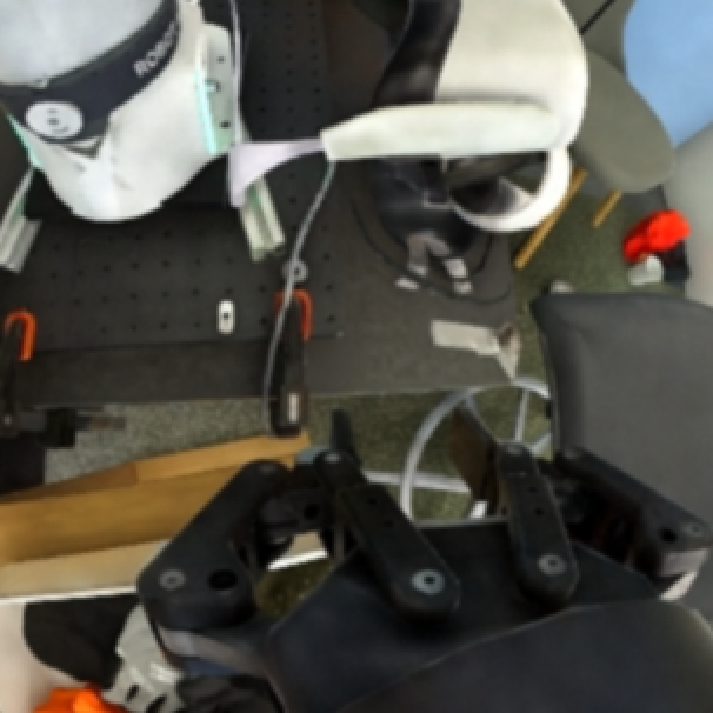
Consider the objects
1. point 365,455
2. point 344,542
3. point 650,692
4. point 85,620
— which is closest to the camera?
point 650,692

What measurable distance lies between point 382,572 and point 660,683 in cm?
5.5

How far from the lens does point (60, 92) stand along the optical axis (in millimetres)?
152

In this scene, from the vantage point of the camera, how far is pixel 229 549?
82 millimetres

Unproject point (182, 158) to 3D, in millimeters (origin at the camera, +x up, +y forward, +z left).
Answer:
(141, 266, 119)

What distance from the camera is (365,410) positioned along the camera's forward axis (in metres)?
1.094

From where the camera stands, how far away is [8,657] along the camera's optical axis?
0.252 m

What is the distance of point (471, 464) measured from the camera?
0.478 ft

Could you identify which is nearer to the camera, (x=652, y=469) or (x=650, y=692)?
(x=650, y=692)

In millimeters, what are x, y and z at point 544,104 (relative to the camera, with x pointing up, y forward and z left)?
(122, 173, -93)

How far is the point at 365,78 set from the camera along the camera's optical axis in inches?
15.16

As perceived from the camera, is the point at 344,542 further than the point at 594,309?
No

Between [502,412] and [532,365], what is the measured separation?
0.177 metres

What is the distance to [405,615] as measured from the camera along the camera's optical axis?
0.066 metres

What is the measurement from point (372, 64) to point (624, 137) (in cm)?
79.0

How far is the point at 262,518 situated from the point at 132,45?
0.224 metres

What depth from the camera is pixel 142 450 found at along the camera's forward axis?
3.169 feet
